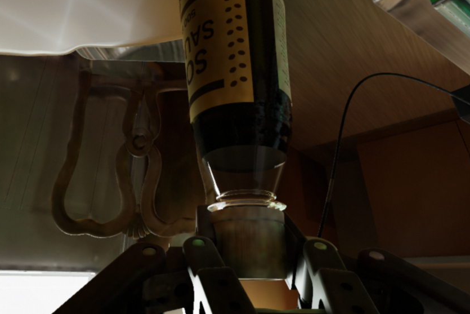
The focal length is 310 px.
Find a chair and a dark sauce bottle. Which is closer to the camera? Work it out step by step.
Chair: at (124, 222), depth ~ 88.0 cm
Dark sauce bottle: at (241, 97), depth ~ 14.3 cm
Comparison: 14.3 < 88.0
Closer: dark sauce bottle
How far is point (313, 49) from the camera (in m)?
1.532
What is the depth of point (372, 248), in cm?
11.7
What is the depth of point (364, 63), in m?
1.627
